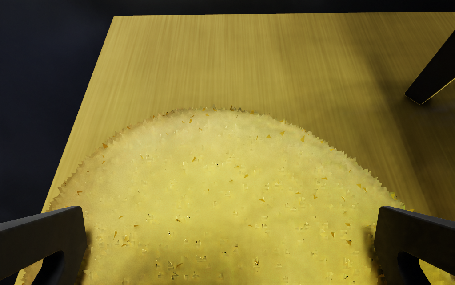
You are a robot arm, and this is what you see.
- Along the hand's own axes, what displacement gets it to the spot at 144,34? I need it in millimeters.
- 92 mm left, 40 mm up and 315 mm forward.
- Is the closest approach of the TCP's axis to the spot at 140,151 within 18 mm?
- No.
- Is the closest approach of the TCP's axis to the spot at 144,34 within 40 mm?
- No.
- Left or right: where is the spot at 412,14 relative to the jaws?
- Right.
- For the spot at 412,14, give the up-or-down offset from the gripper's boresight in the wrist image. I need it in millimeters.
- 60 mm up.
